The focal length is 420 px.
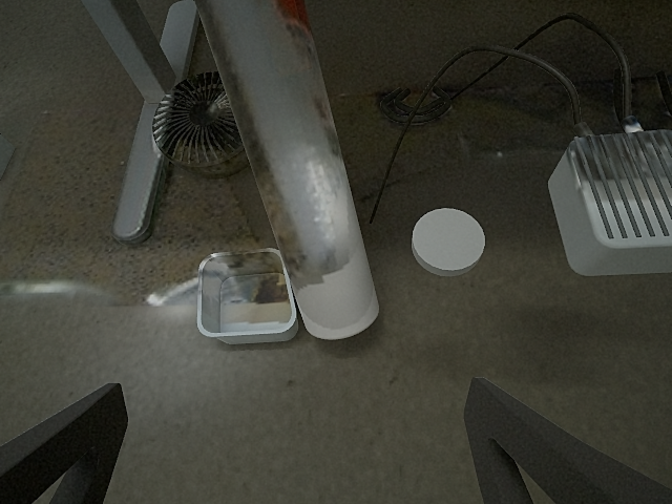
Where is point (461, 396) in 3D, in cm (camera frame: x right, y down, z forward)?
(17.4, 20.0, 58.4)

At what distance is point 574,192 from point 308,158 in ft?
0.84

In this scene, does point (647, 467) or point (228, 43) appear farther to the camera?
point (647, 467)

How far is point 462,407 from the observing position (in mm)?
577

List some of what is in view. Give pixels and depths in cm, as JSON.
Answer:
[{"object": "tub", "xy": [260, 286], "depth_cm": 68.7}]

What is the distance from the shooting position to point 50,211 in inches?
31.69

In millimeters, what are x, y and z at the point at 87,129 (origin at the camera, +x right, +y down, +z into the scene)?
(-529, -261, 897)

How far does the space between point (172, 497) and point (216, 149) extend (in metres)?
0.55

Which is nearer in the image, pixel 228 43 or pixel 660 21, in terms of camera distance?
pixel 228 43

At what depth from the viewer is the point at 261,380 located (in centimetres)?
62.1

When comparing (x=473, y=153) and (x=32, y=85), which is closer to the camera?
(x=473, y=153)

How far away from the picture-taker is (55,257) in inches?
29.74

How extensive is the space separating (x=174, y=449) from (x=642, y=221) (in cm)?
60.7

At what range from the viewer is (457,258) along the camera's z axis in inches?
12.74

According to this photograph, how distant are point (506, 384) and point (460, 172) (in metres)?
0.37

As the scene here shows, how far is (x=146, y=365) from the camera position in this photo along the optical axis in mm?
648

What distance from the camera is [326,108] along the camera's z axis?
0.46 meters

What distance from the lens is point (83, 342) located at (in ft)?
2.22
